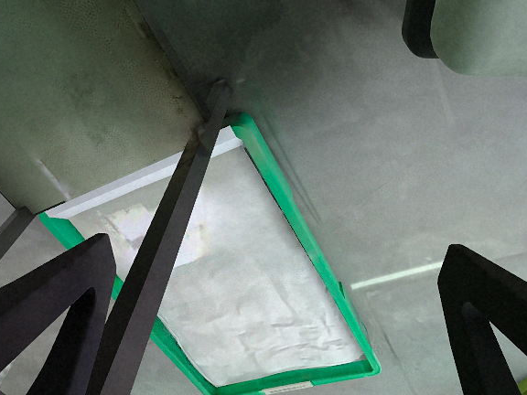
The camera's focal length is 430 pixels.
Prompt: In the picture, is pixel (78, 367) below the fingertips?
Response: yes

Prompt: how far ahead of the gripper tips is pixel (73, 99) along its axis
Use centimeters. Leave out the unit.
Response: 35.3

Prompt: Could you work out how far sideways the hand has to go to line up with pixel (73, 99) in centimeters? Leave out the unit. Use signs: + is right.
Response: -21.6

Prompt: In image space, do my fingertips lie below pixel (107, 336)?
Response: no

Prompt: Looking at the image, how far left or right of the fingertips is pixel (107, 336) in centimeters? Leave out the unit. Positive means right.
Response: -9.1

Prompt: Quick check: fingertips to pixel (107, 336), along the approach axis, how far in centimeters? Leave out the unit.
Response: 6.8

